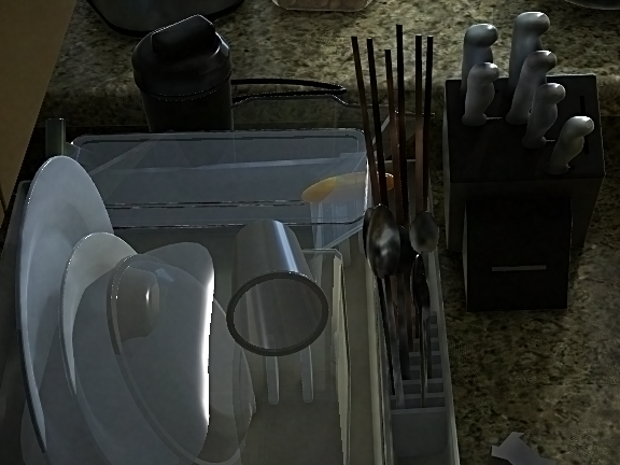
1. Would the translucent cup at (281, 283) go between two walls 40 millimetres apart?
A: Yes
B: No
B
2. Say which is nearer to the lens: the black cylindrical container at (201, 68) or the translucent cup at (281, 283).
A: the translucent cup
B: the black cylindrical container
A
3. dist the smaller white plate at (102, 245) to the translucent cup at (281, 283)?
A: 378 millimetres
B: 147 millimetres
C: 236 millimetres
B
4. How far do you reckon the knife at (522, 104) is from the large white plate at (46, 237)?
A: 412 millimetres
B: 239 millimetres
A
